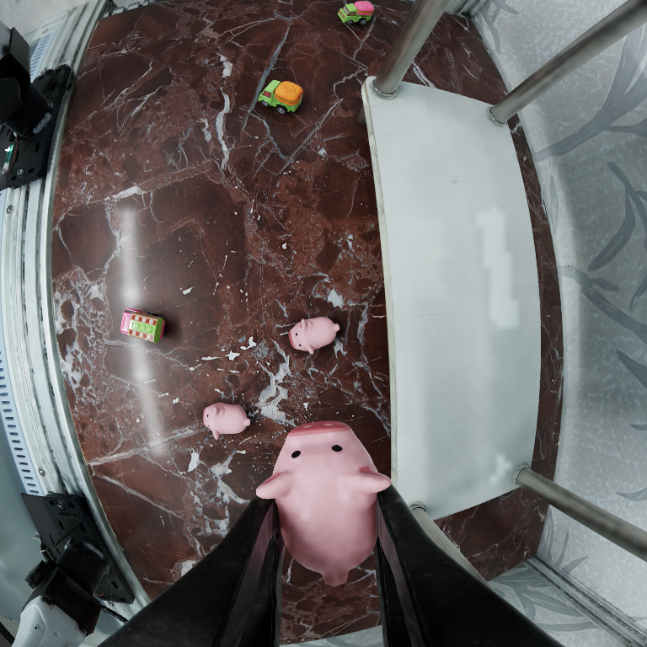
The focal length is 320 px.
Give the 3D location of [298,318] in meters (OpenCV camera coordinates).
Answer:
(-0.026, -0.005, 0.329)

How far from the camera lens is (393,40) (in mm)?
344

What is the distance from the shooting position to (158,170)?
0.971 feet

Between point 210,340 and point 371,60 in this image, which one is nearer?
point 210,340

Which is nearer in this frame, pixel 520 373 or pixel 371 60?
pixel 520 373

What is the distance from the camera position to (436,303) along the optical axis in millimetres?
285

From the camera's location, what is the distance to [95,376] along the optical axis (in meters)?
0.288

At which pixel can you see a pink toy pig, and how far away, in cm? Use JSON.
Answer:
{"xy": [307, 329], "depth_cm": 30.3}

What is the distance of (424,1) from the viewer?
13.9cm

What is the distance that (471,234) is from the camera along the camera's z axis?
0.292m

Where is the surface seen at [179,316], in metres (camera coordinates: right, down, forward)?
(-0.151, -0.007, 0.306)

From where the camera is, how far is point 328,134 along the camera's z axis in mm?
330

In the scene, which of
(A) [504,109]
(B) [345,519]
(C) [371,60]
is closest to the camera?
(B) [345,519]

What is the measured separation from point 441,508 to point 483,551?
9.87 inches

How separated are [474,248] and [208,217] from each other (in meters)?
0.281

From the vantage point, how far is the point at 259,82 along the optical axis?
312 millimetres

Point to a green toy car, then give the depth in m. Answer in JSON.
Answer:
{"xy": [286, 99], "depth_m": 0.290}

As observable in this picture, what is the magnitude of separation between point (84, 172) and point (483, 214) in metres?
0.469

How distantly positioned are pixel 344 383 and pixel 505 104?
0.384 m
